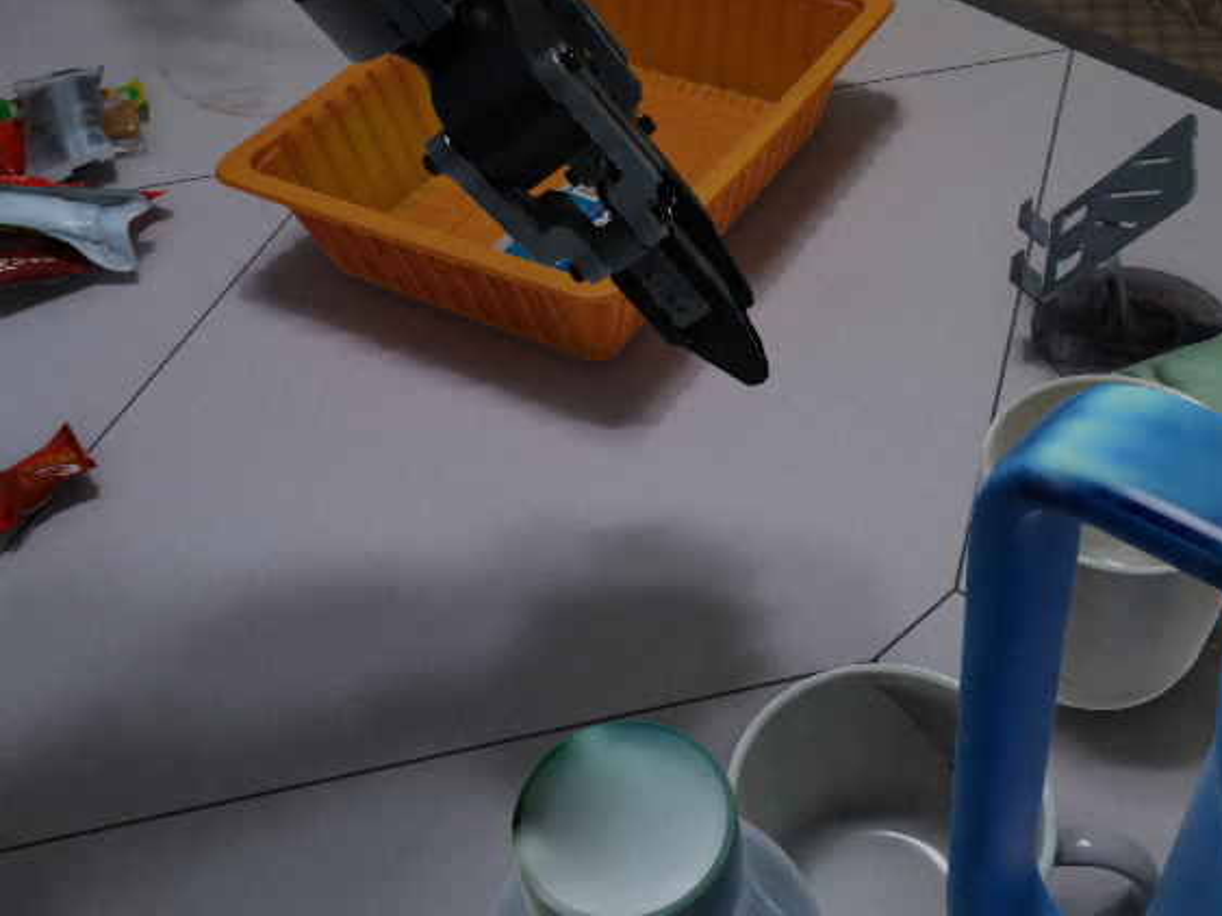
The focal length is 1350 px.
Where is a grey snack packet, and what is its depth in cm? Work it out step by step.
Location: (74, 126)
Edges: (26, 130), (101, 120)
Apparent size = √((101 − 26)² + (130 − 120)²) = 76 px
Physical size ≈ 3.9 cm
Distance = focal length × physical size ÷ apparent size = 1350 × 3.9 ÷ 76 = 69.3 cm
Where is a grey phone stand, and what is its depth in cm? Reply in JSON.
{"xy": [1084, 324], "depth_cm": 55.4}
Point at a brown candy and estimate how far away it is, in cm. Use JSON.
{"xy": [120, 120], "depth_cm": 69.6}
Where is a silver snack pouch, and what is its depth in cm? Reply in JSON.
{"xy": [109, 237], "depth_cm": 61.8}
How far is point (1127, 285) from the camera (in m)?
0.570
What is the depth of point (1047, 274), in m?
0.529
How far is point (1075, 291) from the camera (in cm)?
56.9
